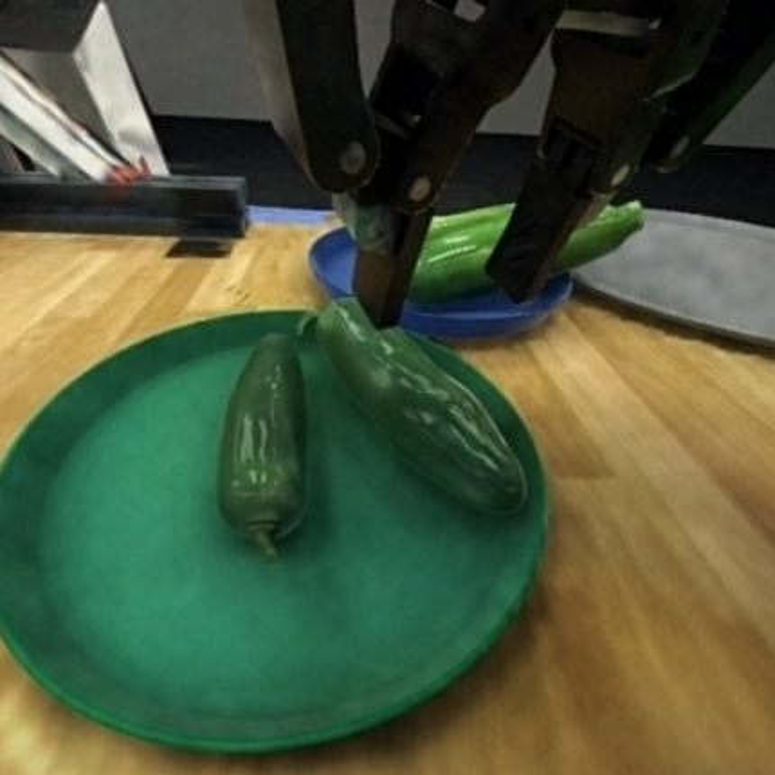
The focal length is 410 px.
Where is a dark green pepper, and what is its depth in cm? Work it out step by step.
Location: (370, 372)
Edge pixels: (384, 438), (447, 374)
Size in the image = √((447 − 384)² + (438 − 374)²) = 90 px
True size ≈ 3.5 cm
Depth = focal length × true size / size in the image = 410 × 3.5 / 90 = 15.9 cm
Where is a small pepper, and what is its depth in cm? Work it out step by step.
Location: (244, 460)
Edge pixels: (218, 447), (308, 449)
Size in the image = √((308 − 218)² + (449 − 447)²) = 90 px
True size ≈ 2.9 cm
Depth = focal length × true size / size in the image = 410 × 2.9 / 90 = 13.2 cm
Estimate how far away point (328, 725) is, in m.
0.084
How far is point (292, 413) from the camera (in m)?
0.146
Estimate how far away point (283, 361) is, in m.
0.167
